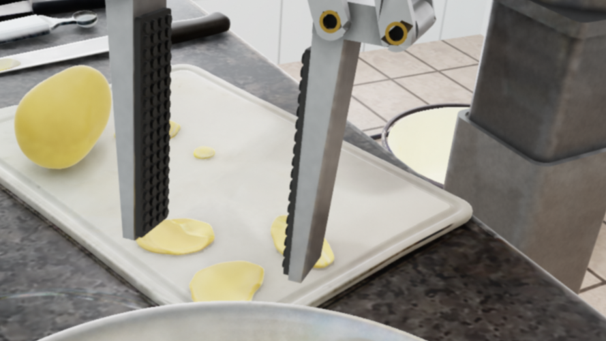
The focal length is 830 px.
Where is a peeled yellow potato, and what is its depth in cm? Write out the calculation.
Position in the image: (75, 121)
Endpoints: (25, 155), (104, 76)
Span in pixels = √((104 - 25)² + (155 - 76)²) = 112 px
Actual span ≈ 9.2 cm
Depth = focal length × actual span / span in pixels = 830 × 9.2 / 112 = 68.2 cm
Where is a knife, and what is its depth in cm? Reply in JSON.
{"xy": [56, 2], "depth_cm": 94.9}
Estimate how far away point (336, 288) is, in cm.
56.6
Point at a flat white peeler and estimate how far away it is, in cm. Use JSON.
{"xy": [35, 26], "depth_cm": 88.0}
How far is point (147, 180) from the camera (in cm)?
27.6
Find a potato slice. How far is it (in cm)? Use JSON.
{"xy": [184, 238], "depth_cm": 59.4}
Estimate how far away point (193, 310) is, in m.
0.333
